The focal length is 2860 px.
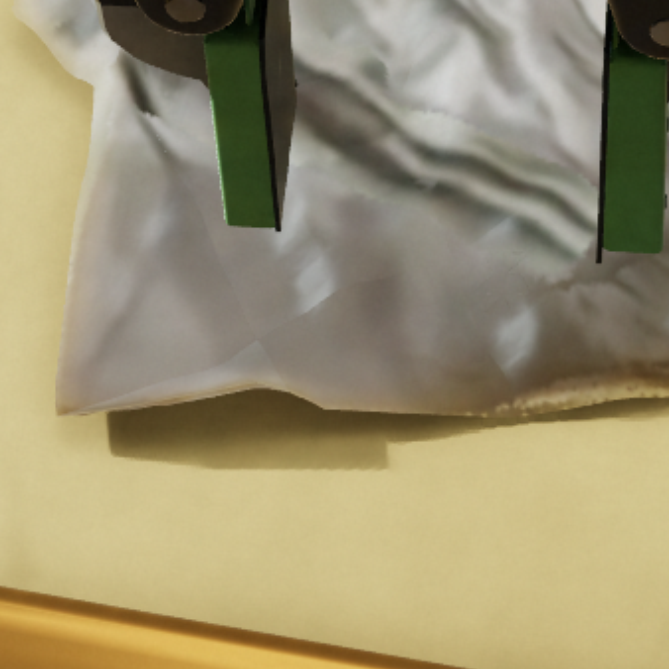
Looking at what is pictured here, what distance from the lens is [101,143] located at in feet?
1.617

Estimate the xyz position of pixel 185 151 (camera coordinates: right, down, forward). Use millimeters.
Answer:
(-26, -31, 493)

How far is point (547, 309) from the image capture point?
1.531 feet

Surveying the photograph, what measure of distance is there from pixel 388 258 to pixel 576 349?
0.114 feet

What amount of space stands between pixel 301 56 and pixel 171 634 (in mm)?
121

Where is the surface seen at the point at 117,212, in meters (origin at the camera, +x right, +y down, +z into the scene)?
(-0.036, -0.020, 0.483)

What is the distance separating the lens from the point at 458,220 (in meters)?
0.473

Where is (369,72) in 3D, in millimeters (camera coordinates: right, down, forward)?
(6, -45, 494)

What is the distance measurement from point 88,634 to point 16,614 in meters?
0.011

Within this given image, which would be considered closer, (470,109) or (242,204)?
(242,204)

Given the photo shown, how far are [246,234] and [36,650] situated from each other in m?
0.089

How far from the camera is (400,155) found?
48.4 cm

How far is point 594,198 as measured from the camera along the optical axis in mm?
474

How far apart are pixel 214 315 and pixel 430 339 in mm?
36

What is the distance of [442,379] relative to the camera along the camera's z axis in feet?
1.522

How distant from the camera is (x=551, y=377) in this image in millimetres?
463

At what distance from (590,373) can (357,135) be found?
0.060 metres

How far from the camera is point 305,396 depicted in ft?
1.507

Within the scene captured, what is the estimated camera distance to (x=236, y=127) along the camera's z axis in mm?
331
